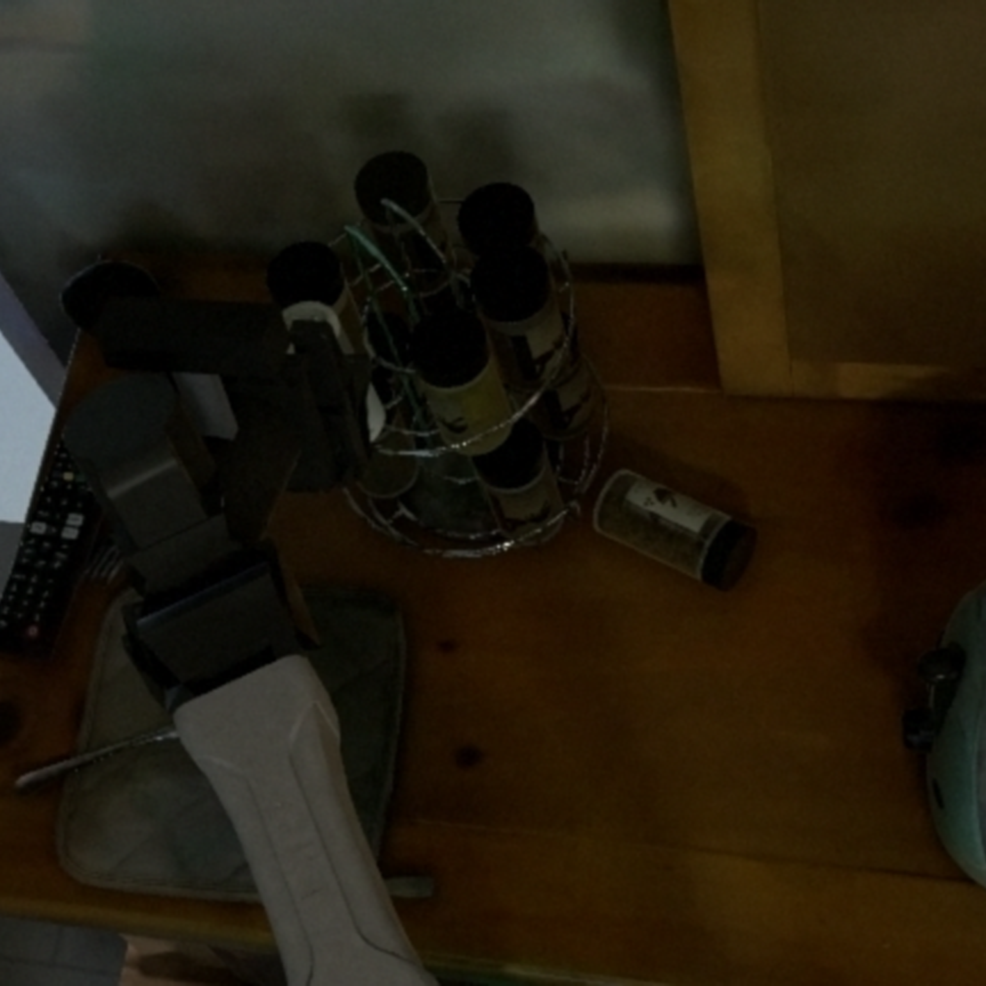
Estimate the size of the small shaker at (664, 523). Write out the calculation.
True span ~ 7.6 cm
Edge pixels: (600, 493), (709, 545)
Apparent span = sqrt((709 - 600)**2 + (545 - 493)**2) = 121 px
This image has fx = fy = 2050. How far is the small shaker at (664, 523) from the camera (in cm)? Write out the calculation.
Distance from the camera = focal length * true span / apparent span = 2050 * 7.6 / 121 = 128.8 cm
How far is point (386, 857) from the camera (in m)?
1.24
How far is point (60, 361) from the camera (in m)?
1.70
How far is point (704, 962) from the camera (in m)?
1.15
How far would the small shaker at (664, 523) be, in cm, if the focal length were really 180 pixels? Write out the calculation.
Distance from the camera = focal length * true span / apparent span = 180 * 7.6 / 121 = 11.3 cm
